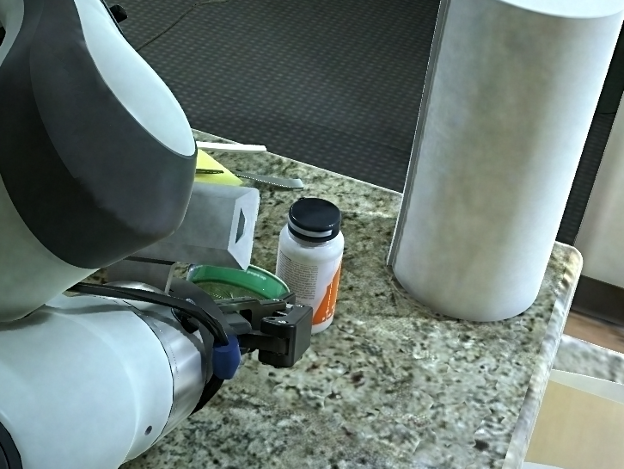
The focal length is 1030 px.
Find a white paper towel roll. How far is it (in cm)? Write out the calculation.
Location: (504, 176)
Edges: (416, 123), (580, 156)
Apparent span = sqrt((580 - 416)^2 + (156 - 123)^2) = 167 px
True span ≈ 13.1 cm
Depth = focal length * true span / apparent span = 1030 * 13.1 / 167 = 80.8 cm
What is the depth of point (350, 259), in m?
0.915
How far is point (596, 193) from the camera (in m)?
2.281
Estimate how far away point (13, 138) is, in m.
0.399
